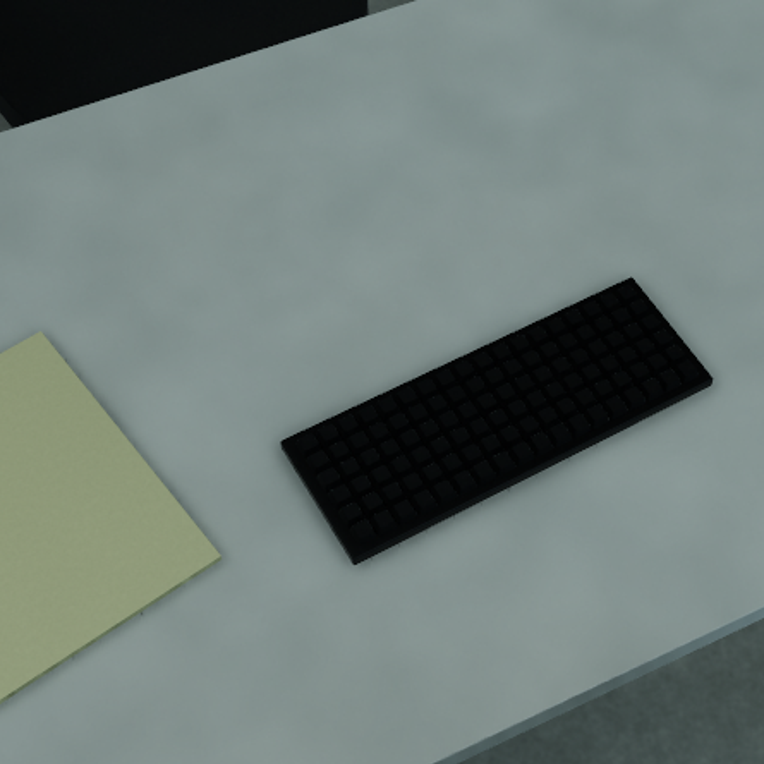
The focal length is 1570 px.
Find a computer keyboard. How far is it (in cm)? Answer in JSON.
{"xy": [617, 335], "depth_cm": 139.3}
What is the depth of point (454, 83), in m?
1.576
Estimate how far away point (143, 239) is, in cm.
144.9
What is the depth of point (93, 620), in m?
1.233
